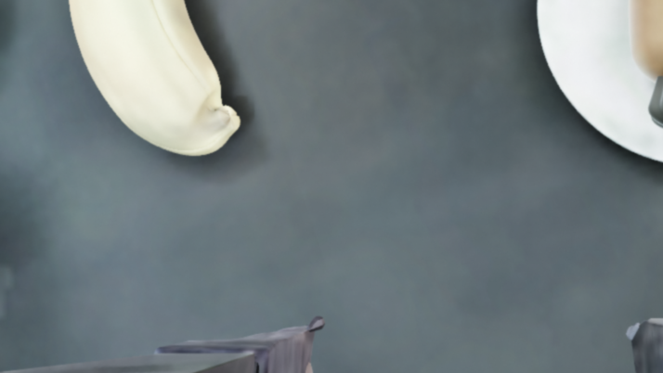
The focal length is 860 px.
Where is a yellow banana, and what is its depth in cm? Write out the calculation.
Pixel: (142, 57)
Opposite edges: (76, 35), (186, 10)
Apparent size = sqrt((186 - 76)**2 + (35 - 10)**2) = 113 px
Actual size ~ 3.3 cm
Distance = focal length * actual size / apparent size = 860 * 3.3 / 113 = 25.1 cm
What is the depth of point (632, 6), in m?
0.261
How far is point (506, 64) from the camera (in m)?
0.287
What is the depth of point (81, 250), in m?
0.277
